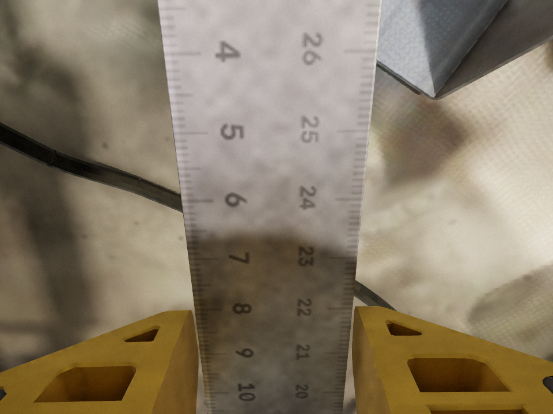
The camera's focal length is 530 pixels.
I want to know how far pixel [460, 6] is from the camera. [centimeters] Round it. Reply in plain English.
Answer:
In camera coordinates, pixel [460, 6] has a depth of 17 cm.
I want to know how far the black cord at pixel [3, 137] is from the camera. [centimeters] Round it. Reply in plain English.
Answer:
In camera coordinates, the black cord at pixel [3, 137] has a depth of 17 cm.
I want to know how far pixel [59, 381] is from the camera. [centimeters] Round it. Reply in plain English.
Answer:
In camera coordinates, pixel [59, 381] has a depth of 7 cm.
